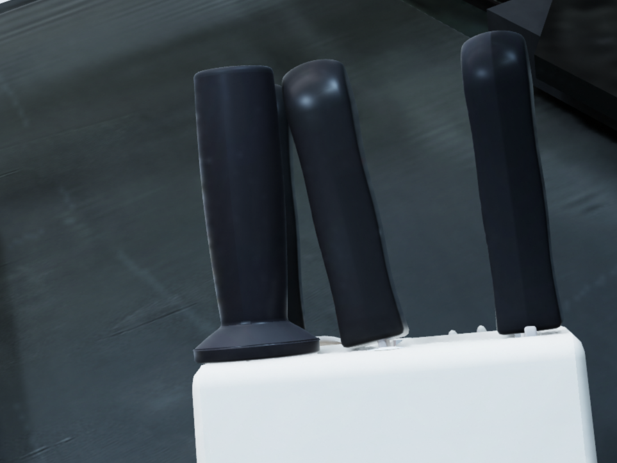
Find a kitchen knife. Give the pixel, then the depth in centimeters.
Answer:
(357, 304), 35.4 centimeters

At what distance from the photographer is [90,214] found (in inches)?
26.86

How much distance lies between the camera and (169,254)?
652 mm

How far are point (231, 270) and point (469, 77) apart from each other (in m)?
0.056

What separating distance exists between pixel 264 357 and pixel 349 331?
17mm

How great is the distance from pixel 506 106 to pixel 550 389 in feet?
0.169

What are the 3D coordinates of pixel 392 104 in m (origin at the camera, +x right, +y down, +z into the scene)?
(0.031, -0.047, 0.726)

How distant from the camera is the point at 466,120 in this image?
70.7 centimetres

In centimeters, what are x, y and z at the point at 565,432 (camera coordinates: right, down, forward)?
(4.5, 3.5, 34.0)

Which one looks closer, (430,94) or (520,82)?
(520,82)

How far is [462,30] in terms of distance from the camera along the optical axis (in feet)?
2.548

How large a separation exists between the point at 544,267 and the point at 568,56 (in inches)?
12.49

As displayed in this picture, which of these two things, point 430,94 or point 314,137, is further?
point 430,94

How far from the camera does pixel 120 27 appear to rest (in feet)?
2.681

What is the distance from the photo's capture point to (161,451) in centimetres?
55.8

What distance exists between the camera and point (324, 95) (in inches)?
14.11

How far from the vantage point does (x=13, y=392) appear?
0.593 m

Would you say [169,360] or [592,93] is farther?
[592,93]

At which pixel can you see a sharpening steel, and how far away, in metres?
(229,106), 0.355 metres
